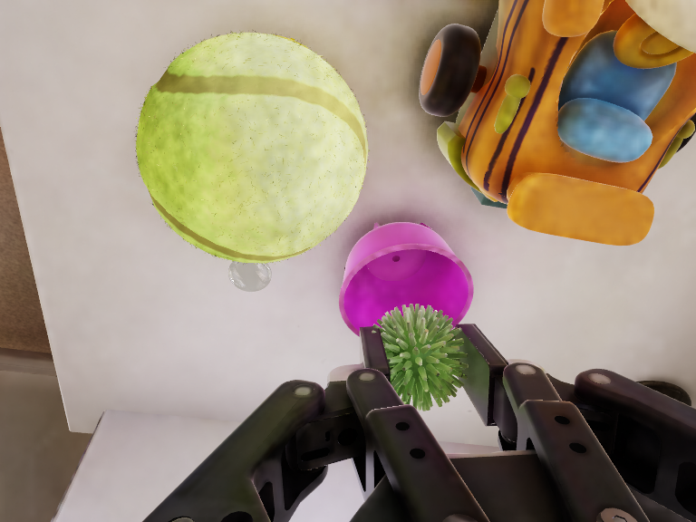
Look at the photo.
Compute the norm of the vector from the green spiky ball located at x=411, y=340 to the tennis ball located at x=241, y=123. Use centimeters. Digits only. -> 9.2
Compute the norm of the vector from the surface at x=631, y=230 to the surface at x=54, y=155. Use centimeters. Digits only. -> 21.6
Compute the norm of the vector from the surface at x=20, y=451 to the surface at x=621, y=363. Use centimeters. Digits only. -> 151.4
Compute the norm of the vector from the surface at x=192, y=429 to the surface at x=380, y=453. Use centimeters. Digits only. -> 22.7
